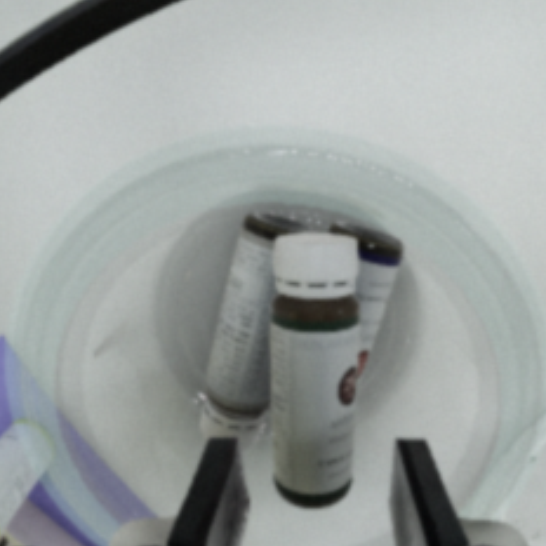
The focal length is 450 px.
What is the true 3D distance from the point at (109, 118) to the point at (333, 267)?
About 9.5 centimetres

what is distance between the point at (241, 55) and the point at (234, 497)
About 12.7 centimetres

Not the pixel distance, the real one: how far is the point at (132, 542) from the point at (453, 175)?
About 13.8 centimetres

